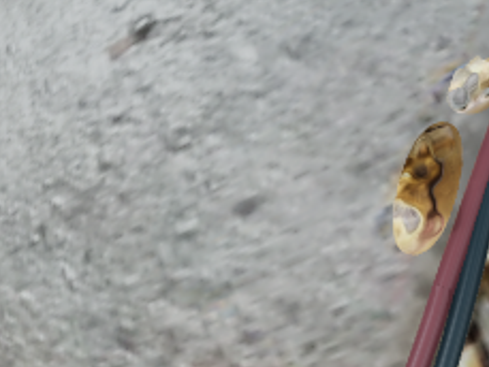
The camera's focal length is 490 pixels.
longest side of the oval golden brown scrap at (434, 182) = 0.084 m
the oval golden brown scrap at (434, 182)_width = 0.038 m
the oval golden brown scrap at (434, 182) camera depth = 0.286 m
